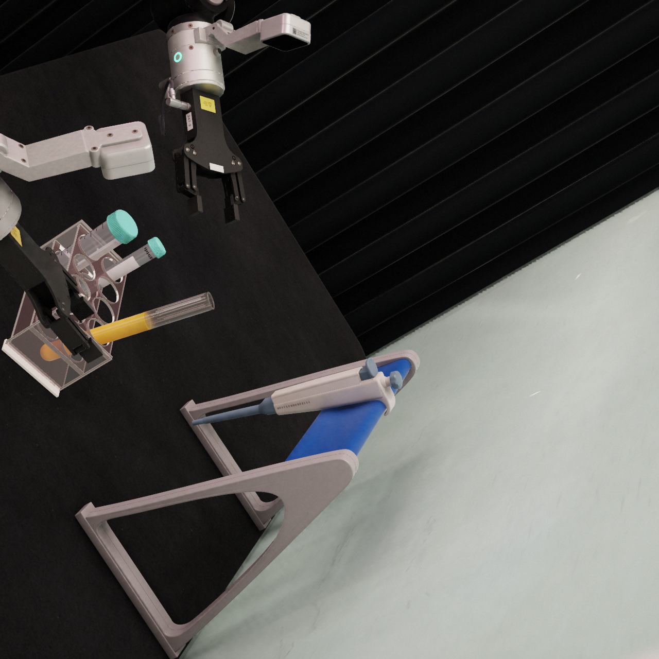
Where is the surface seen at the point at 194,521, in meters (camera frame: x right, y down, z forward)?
(-0.145, 0.207, 1.466)

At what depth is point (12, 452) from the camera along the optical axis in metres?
1.263

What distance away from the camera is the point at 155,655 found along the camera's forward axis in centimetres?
129.8

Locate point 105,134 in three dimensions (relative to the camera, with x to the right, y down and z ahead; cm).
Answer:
(-17.8, -15.5, 108.2)

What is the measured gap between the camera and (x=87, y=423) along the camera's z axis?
138.6cm

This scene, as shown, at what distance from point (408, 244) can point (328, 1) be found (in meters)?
0.389

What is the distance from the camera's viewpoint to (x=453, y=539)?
3.901 feet

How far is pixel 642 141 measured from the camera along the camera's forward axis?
208.3cm

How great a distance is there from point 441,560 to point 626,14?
1.160 meters

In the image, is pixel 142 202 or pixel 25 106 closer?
pixel 25 106

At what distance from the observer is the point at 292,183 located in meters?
2.132

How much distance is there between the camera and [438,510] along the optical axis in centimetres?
128.4

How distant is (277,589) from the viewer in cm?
135.5

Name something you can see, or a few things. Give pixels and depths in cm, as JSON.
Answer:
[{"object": "large centrifuge tube", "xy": [99, 237], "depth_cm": 139.1}, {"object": "test tube", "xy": [107, 334], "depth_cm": 134.3}, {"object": "small centrifuge tube", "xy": [148, 255], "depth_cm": 142.8}]

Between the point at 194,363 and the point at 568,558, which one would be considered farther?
the point at 194,363

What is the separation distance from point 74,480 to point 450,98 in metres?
1.042

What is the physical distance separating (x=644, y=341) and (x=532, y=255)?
29.56 inches

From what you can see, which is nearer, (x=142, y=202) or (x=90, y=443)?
(x=90, y=443)
